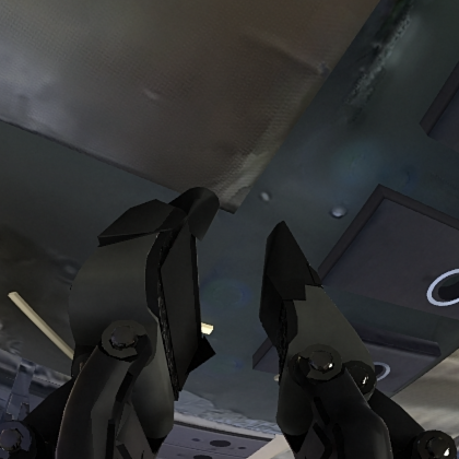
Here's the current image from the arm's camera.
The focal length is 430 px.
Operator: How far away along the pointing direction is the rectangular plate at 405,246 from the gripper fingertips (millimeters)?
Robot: The forward offset of the rectangular plate at 405,246 from the gripper's fingertips along the gripper's axis is 23 mm.
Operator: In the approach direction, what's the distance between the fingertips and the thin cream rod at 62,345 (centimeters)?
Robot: The fingertips would come level with the thin cream rod at 62,345 after a forward move of 3.1 cm.
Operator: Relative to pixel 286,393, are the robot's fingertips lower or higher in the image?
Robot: The robot's fingertips are higher in the image.
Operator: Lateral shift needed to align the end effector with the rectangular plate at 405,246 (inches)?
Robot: To line the gripper up with the rectangular plate at 405,246, it needs to move 2.7 in to the right.
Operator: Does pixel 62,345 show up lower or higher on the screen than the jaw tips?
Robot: In the frame, pixel 62,345 appears lower than the jaw tips.
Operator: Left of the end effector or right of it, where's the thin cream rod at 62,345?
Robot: With respect to the fingers, the thin cream rod at 62,345 is located on the left.
